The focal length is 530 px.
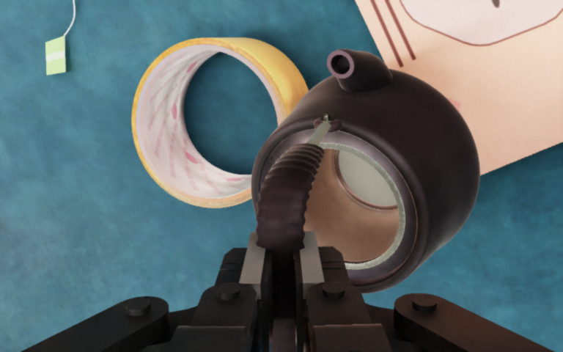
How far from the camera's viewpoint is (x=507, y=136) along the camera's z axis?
0.284 metres

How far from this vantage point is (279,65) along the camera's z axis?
0.283 m

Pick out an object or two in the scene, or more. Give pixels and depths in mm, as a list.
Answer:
- black teapot (433,152): 202 mm

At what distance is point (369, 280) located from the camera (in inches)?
8.77

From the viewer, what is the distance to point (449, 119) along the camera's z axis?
216 mm

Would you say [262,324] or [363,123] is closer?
[262,324]

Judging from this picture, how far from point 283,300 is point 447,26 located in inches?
7.70

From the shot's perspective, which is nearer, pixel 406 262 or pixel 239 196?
pixel 406 262

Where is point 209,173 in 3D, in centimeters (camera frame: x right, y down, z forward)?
(-4.5, -0.2, 32.7)

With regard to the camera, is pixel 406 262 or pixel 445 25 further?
pixel 445 25

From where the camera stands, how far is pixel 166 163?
30.4cm

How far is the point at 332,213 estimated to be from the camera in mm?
256

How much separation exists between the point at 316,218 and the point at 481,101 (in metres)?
0.114

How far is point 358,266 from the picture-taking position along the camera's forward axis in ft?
0.735

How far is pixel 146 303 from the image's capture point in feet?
0.356

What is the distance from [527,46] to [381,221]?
119 mm

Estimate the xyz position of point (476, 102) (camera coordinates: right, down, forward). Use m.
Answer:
(0.105, -0.040, 0.284)

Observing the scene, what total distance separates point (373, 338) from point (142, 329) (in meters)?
0.045
